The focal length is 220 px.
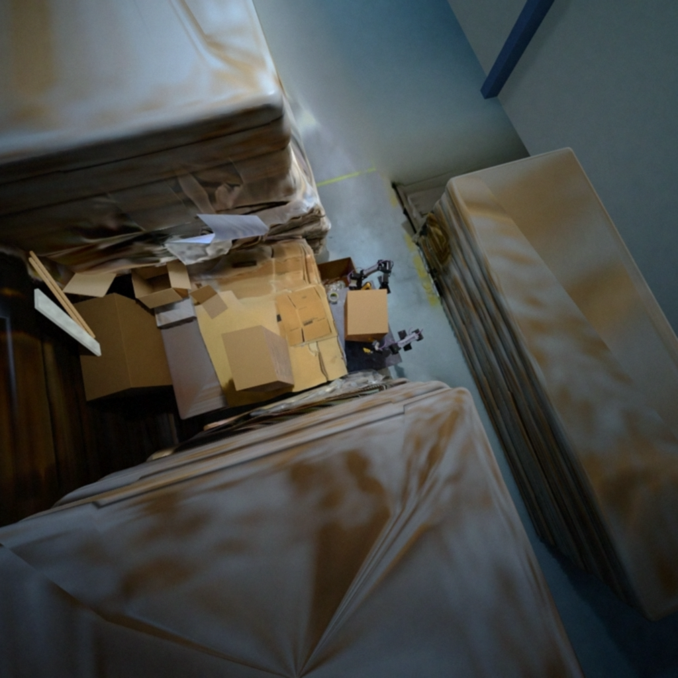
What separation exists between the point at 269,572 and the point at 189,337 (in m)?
1.858

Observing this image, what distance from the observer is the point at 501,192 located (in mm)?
2207

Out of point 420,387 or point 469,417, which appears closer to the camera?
point 469,417

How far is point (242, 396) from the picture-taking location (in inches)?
73.43

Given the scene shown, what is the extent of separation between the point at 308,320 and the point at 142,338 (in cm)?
131.8

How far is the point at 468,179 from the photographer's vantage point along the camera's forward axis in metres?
2.218

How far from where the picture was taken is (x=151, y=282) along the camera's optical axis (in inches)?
76.73

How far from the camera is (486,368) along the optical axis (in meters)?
2.565

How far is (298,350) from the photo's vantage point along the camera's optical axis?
76.82 inches

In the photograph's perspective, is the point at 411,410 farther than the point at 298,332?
No

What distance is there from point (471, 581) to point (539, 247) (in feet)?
8.776

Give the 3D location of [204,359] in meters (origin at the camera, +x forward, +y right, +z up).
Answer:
(1.935, -1.196, -0.185)

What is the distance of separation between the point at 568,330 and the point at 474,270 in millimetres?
977

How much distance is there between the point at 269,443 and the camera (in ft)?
2.708

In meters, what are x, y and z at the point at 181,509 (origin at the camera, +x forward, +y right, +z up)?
(0.699, -0.507, -0.547)

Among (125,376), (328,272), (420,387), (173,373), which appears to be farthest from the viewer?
(328,272)

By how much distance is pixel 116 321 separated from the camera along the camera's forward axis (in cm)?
156.9
